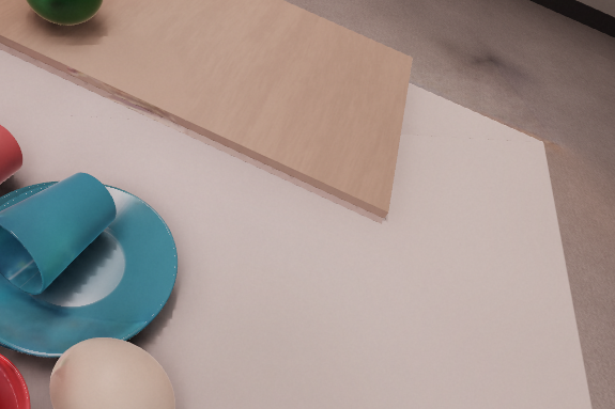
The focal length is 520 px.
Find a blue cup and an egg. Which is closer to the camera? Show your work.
Blue cup: pixel (64, 215), depth ≈ 24.7 cm
Egg: pixel (116, 389), depth ≈ 20.6 cm
Depths: 20.6 < 24.7
Answer: egg
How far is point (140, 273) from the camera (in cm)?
27.7
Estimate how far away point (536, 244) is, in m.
0.41
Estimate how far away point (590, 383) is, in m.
1.28
